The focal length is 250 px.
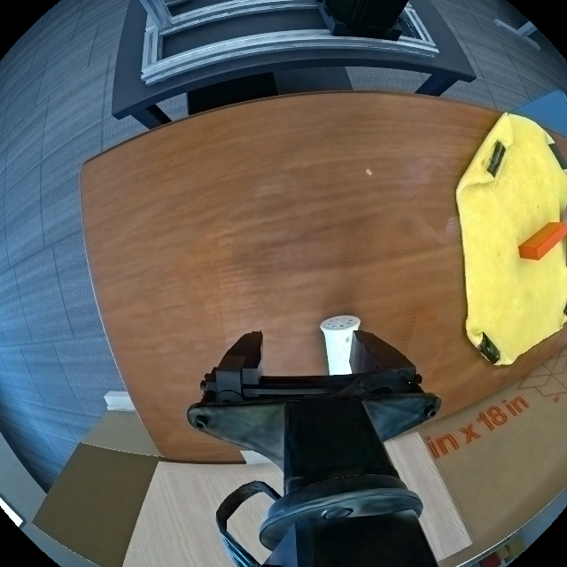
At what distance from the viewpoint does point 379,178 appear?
0.567ft

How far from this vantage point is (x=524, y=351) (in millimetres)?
198

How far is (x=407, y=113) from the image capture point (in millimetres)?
162

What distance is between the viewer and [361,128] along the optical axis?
0.544ft

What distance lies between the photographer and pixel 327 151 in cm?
16.9

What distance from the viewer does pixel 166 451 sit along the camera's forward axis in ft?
0.719

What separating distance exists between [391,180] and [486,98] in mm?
1455

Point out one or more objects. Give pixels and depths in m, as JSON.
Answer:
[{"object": "orange block", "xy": [545, 236], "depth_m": 0.154}]

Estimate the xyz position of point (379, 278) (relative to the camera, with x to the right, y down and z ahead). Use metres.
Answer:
(0.076, -0.004, 0.186)

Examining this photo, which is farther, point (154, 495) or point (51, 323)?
point (51, 323)

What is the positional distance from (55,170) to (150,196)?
133.3cm

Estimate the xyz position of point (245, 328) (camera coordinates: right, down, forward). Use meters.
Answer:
(-0.030, 0.035, 0.192)

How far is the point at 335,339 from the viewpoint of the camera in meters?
0.167

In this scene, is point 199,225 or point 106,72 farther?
point 106,72

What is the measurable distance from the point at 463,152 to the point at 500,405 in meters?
0.285

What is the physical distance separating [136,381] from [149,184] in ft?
0.602

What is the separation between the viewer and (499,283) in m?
0.185
